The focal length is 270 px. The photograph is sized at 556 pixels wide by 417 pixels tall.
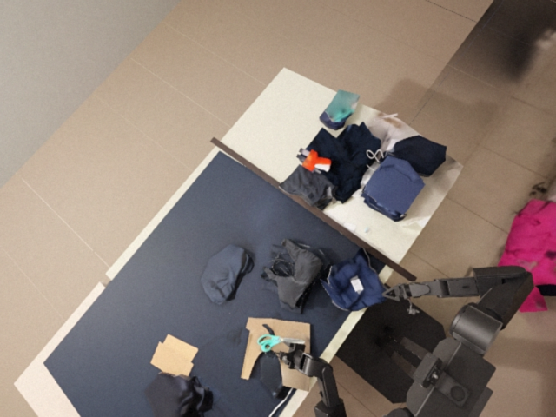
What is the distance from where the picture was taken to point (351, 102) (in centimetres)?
158.6

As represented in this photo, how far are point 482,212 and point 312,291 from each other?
172.9 cm

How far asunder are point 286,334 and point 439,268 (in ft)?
4.791

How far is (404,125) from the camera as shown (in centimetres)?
159.0

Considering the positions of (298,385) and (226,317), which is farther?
(226,317)

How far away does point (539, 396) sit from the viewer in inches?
73.53

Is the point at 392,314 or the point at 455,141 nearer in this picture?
the point at 392,314

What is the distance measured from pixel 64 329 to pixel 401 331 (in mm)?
2060

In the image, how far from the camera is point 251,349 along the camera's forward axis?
136.3 centimetres

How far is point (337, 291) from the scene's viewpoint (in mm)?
1323

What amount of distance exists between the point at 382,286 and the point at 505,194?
1.713 metres

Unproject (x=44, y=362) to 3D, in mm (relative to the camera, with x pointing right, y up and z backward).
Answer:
(-1267, -838, -1482)

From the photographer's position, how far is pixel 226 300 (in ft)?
4.729

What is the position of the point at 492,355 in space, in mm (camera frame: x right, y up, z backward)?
(1538, -1058, -1959)

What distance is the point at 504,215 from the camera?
218.9cm

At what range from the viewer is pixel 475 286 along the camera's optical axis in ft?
3.655

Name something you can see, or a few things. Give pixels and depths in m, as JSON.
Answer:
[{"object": "teal cloth", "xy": [340, 109], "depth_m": 1.581}, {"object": "dark navy garment", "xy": [347, 146], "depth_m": 1.506}]

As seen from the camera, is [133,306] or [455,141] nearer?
[133,306]
